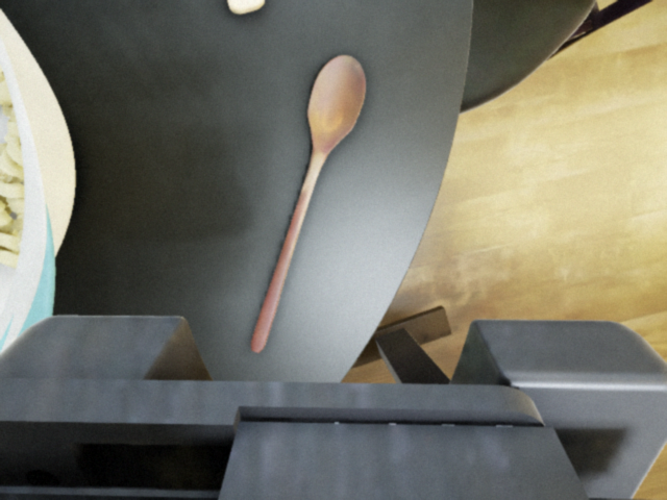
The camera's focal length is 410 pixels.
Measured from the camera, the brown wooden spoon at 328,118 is 314 millimetres away.
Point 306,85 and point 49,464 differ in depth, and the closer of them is point 49,464.
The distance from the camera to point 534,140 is 1120 millimetres.
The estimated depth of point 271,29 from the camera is 306 millimetres.
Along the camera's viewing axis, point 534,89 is 1101 millimetres out.
